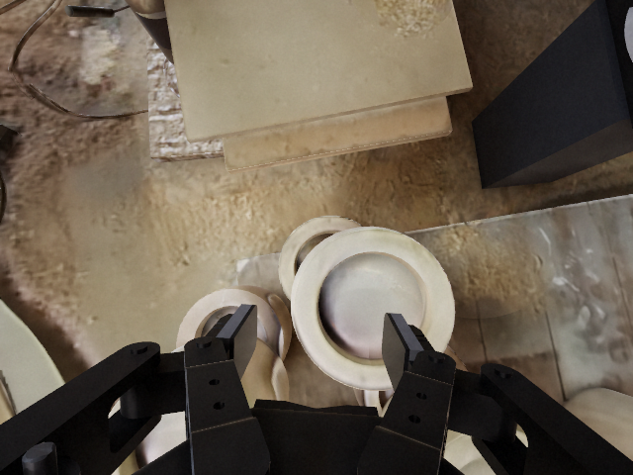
How far apart are the brown board at [431, 112] and point [526, 143] in real space, point to point? -> 239 mm
Which object lies further away from the lens, the brown board at [431, 112] or point [617, 245]? -> point [617, 245]
depth of point [341, 221] -> 385 mm
Length of the straight line joining point [498, 465] and point [541, 322]? -> 518 mm
